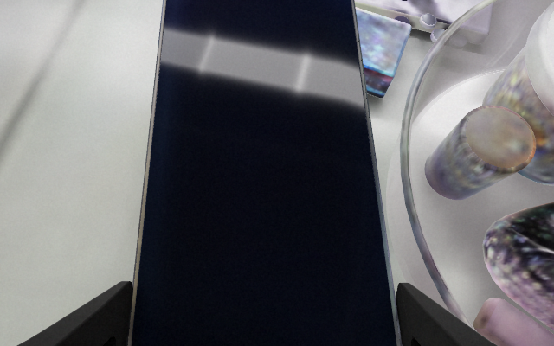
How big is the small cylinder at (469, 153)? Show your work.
Actual size ≈ 4.9 cm
Opposite edges: (426, 177), (527, 123)
Size in the image = √((527 - 426)² + (177 - 123)²) = 115 px
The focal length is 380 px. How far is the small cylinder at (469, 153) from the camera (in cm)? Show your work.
Distance from the camera = focal length · actual size / size in the image = 380 · 4.9 / 115 = 16.2 cm
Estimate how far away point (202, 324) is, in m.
0.105
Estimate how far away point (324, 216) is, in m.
0.116
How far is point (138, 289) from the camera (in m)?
0.108
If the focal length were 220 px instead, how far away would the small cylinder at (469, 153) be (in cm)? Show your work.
Distance from the camera = focal length · actual size / size in the image = 220 · 4.9 / 115 = 9.4 cm
